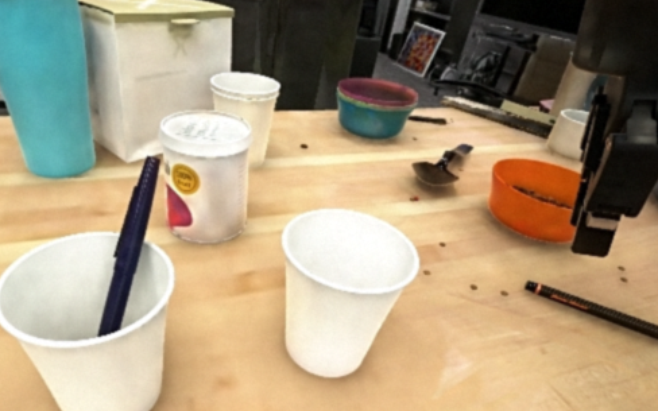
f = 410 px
- camera depth of pixel x=4, y=27: 33 centimetres
- straight-line distance the white cup at x=351, y=267 to pixel x=395, y=306: 7 centimetres
- real distance pixel x=113, y=64 to pixel x=4, y=27: 10 centimetres
- sensor-to-pixel x=192, y=205 distance: 34 centimetres
- depth at the white cup at x=351, y=267: 29 centimetres
- nearer to lens (pixel x=395, y=306 / pixel x=379, y=139): pixel x=395, y=306
- pixel x=530, y=240 → pixel x=192, y=205 length: 35 centimetres
- pixel x=33, y=113 distance from lens: 37 centimetres
